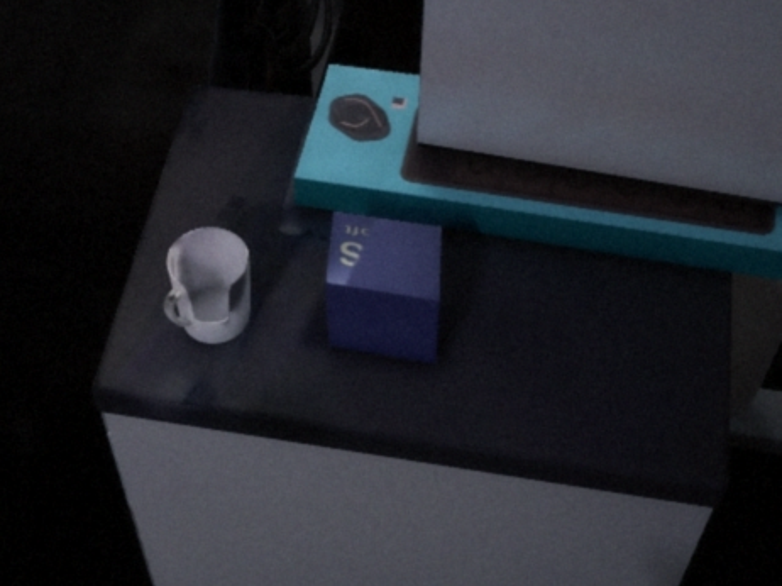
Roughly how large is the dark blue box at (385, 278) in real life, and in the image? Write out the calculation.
True size ≈ 12.0 cm
Edges: (377, 353), (392, 220)
Apparent size = √((392 − 377)² + (353 − 220)²) = 134 px
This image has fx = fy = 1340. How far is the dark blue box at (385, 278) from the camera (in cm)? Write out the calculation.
Distance from the camera = focal length × true size / apparent size = 1340 × 12.0 / 134 = 120.0 cm
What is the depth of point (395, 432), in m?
1.15
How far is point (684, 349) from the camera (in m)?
1.18
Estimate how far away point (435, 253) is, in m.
1.15
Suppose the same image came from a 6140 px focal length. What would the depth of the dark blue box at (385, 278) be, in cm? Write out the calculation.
Distance from the camera = focal length × true size / apparent size = 6140 × 12.0 / 134 = 549.9 cm
